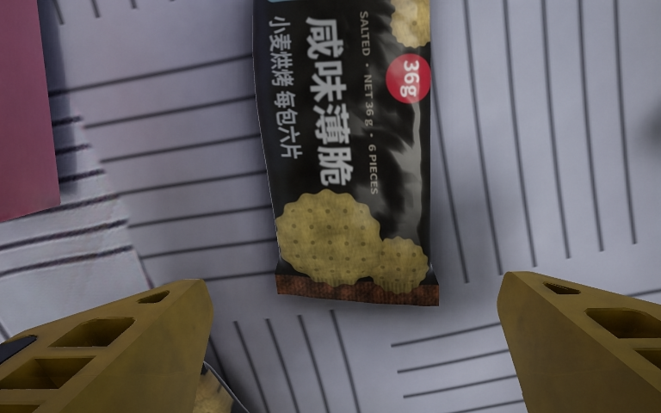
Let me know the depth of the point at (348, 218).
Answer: 4.7in or so.
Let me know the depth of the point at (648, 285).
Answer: 5.5in or so.
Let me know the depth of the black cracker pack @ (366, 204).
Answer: 4.7in or so.
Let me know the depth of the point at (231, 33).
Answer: 4.8in or so.
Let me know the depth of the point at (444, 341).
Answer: 5.8in or so.
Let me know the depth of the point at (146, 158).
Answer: 5.4in or so.
